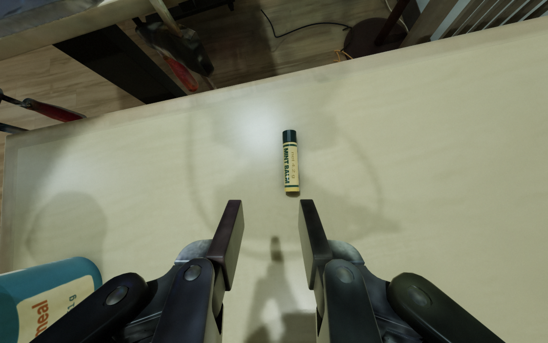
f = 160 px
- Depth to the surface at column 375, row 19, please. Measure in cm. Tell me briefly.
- Roughly 102.8 centimeters.
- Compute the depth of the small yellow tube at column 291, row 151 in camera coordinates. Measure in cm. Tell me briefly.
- Roughly 17.5 centimeters.
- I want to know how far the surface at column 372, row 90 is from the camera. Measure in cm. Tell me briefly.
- 19.4 centimeters from the camera.
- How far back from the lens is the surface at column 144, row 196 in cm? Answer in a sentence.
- I'd estimate 19.7 centimeters.
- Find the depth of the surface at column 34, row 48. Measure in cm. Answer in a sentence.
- Its depth is about 19.8 centimeters.
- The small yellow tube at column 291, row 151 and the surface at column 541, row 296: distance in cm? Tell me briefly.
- approx 27.6 centimeters
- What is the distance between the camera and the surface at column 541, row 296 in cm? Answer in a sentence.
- I'd say 15.6 centimeters.
